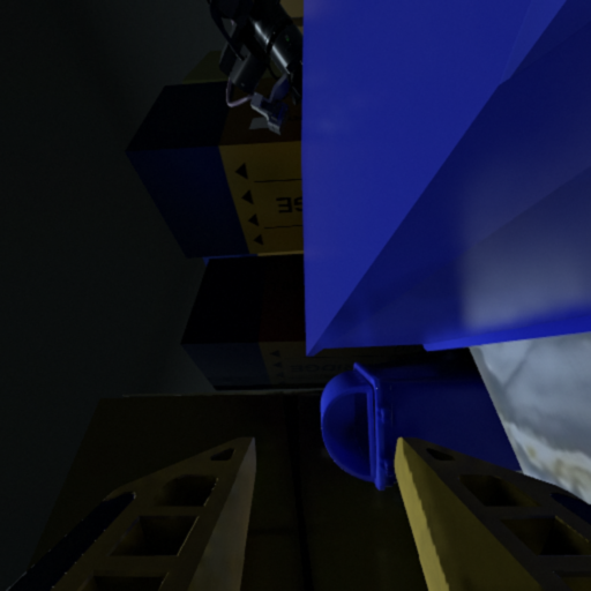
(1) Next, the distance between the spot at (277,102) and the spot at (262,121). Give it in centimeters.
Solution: 71.9cm.
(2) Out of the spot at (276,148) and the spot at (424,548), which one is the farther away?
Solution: The spot at (276,148).
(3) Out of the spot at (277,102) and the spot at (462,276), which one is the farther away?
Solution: The spot at (277,102).
